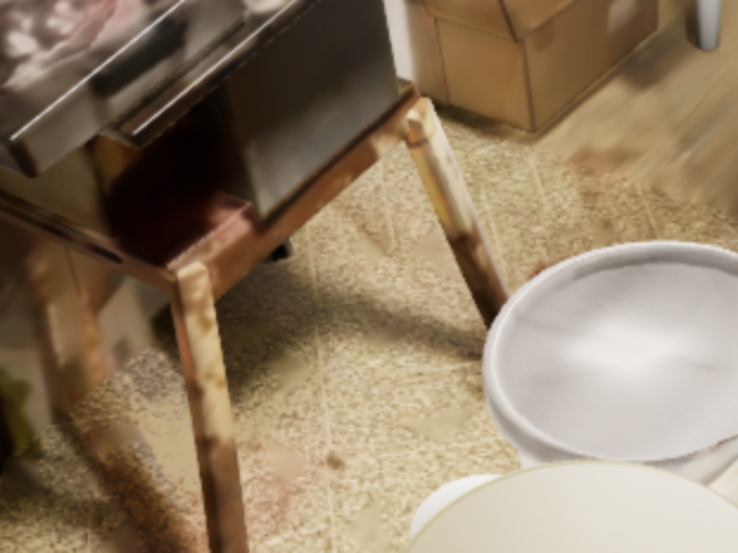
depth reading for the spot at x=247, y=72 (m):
2.05
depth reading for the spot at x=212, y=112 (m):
2.06
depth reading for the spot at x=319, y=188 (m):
2.24
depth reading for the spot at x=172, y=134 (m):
2.13
